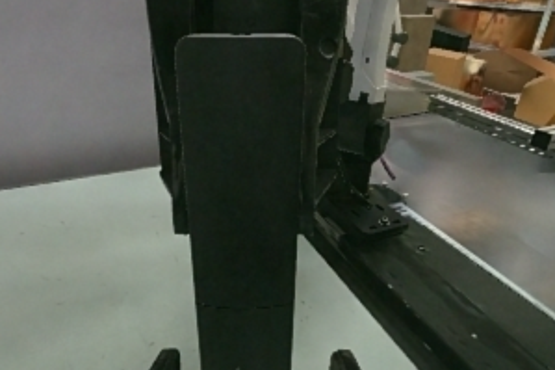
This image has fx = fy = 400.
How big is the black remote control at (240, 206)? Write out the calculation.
True size ≈ 9.4 cm
Opposite edges: (240, 33), (240, 308)
Size in pixels = 308 - 33 = 275 px
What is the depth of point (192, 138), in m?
0.123
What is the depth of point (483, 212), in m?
0.572
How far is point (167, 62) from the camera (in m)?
0.164
